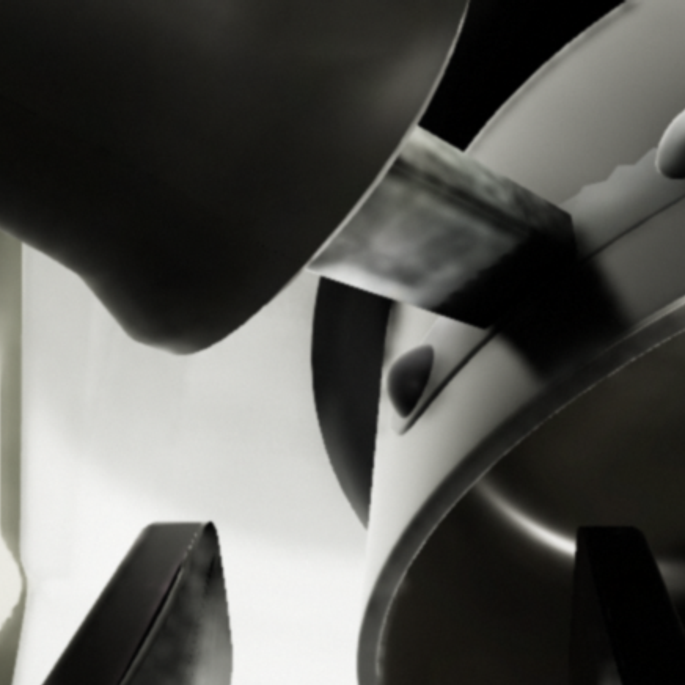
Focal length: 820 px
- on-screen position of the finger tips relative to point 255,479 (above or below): below
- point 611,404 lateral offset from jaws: right 0.036 m
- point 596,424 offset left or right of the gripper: right 0.033 m
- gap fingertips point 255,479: 0.104 m
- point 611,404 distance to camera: 0.151 m
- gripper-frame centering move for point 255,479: left 0.039 m / down 0.034 m
